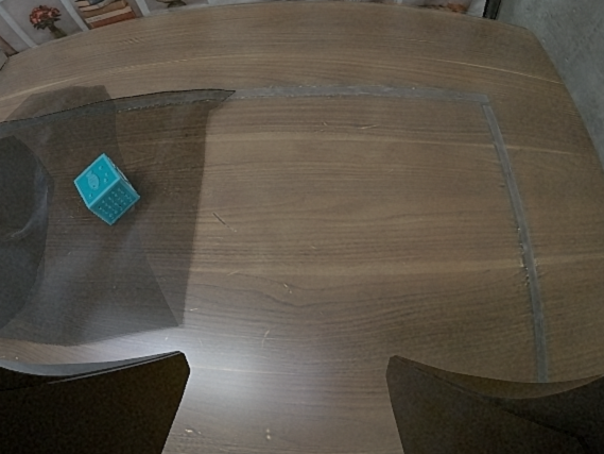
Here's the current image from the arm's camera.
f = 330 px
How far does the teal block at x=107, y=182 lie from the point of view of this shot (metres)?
approximately 0.339 m
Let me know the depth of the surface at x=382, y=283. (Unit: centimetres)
approximately 34.8 cm
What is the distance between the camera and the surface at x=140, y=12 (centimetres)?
approximately 53.7 cm
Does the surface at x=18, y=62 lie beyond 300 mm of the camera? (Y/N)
Y
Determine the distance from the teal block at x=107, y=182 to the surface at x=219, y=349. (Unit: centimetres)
approximately 22.7 cm
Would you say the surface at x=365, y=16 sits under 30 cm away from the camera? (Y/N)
N
